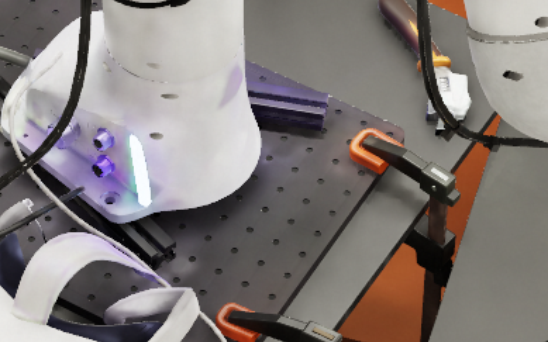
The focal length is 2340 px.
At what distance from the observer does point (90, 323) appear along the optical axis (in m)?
1.917

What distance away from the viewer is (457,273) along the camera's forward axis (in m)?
1.968

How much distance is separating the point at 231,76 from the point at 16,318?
26.0cm

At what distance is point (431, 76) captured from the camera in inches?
54.95

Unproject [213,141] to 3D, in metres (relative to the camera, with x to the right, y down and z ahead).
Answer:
(-0.049, -0.024, 1.904)

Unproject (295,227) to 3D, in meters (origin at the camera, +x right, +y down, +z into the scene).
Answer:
(0.018, 0.047, 1.967)

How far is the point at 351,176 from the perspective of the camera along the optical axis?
200.3cm

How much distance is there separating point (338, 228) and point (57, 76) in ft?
0.880

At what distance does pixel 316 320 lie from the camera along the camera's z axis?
75.65 inches

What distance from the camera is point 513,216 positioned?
6.592 feet

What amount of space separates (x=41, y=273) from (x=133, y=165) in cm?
15.3

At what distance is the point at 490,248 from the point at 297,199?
168 millimetres

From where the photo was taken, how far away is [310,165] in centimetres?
201.0

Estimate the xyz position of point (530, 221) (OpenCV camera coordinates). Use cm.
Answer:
(21.8, 4.3, 200.6)

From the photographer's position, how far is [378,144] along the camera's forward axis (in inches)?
78.64

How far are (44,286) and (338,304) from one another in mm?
269

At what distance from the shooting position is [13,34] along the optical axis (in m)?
2.104
